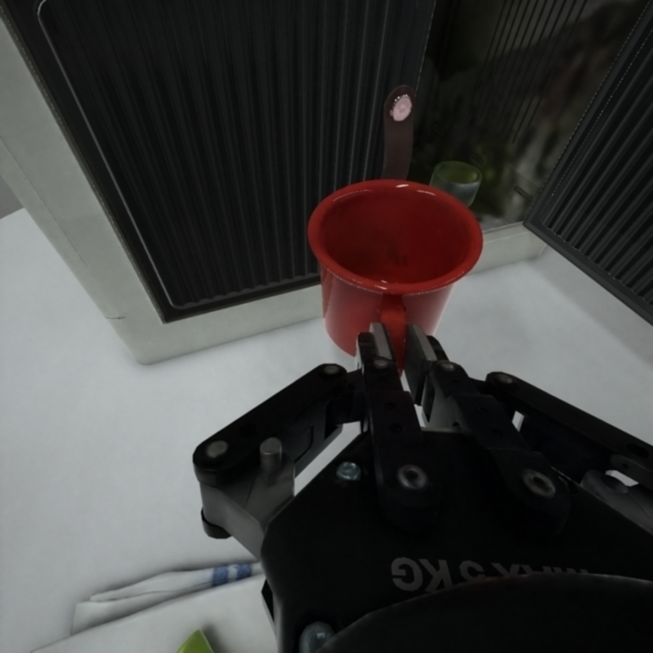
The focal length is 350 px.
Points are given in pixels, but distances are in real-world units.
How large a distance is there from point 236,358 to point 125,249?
0.13m

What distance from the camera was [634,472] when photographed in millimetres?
87

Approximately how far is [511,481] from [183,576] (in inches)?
8.41

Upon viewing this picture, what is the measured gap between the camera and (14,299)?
350 mm

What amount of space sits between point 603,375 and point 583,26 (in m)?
0.32

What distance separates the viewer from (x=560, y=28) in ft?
1.11

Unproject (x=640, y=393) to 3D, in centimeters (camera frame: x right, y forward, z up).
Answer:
(28.1, 30.9, -6.0)

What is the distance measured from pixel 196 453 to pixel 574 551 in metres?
0.08

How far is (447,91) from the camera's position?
493 millimetres

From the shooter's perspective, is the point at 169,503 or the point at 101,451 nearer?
the point at 169,503

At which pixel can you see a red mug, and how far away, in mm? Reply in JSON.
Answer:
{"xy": [402, 250], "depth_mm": 241}

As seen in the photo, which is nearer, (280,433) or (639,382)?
(280,433)

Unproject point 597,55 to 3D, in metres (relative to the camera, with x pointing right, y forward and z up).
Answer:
(0.247, 0.315, 0.247)

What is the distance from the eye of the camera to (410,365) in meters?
0.15

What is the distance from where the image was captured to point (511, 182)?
1.406 ft

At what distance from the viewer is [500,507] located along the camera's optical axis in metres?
0.07

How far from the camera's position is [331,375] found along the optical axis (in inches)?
4.60

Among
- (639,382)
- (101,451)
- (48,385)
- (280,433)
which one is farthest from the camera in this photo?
(639,382)
